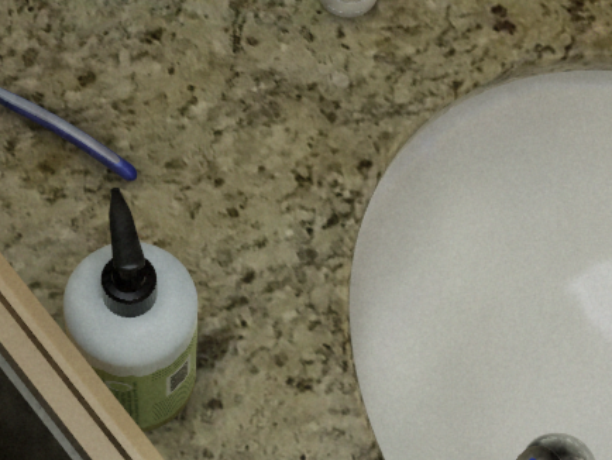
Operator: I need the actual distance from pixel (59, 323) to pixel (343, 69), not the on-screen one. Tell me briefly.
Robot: Looks like 22.5 centimeters.
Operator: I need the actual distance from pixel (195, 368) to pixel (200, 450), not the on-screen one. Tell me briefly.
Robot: Looks like 4.6 centimeters.
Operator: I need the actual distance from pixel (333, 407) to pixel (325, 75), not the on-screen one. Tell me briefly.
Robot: Looks like 20.2 centimeters.
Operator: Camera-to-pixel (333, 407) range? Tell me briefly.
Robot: Estimated at 107.3 centimeters.
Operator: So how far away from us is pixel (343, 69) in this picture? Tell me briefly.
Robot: 115.1 centimeters or so.
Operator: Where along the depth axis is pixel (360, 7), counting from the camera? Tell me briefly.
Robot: 115.4 centimeters.
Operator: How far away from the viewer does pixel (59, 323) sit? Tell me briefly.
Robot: 108.3 centimeters or so.
